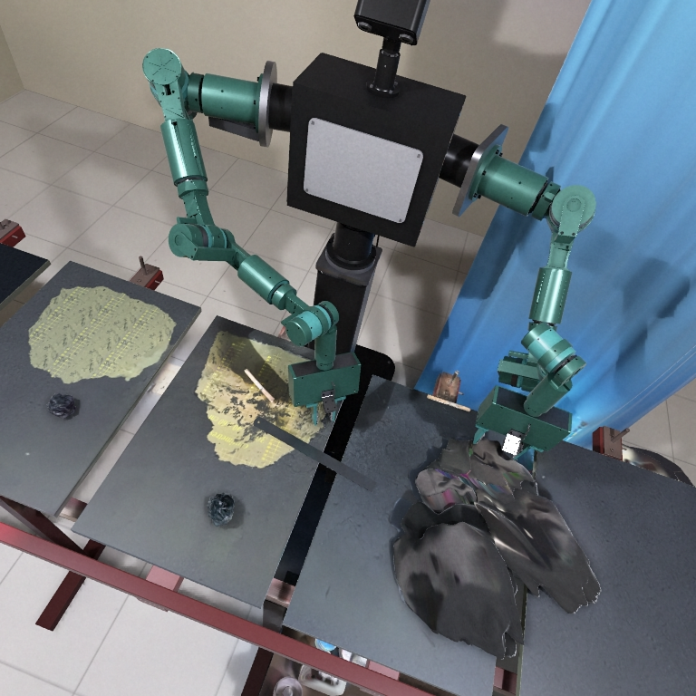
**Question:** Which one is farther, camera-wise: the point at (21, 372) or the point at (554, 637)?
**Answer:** point at (21, 372)

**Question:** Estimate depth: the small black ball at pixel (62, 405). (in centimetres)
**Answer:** 104.2

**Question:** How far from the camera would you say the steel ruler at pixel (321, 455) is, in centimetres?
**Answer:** 108.9

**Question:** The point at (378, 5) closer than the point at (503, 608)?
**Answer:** yes

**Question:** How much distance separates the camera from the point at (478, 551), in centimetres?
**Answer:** 92.2

